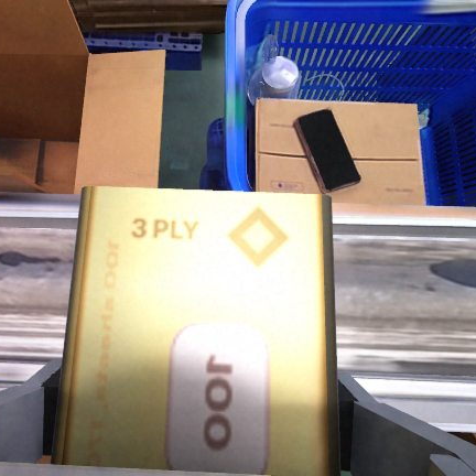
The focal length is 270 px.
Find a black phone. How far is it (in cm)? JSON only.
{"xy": [324, 126], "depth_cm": 53.7}
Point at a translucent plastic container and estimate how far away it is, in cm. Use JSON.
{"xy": [273, 84], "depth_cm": 55.8}
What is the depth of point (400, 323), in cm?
27.1
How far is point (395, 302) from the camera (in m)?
0.28
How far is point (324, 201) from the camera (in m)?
0.07
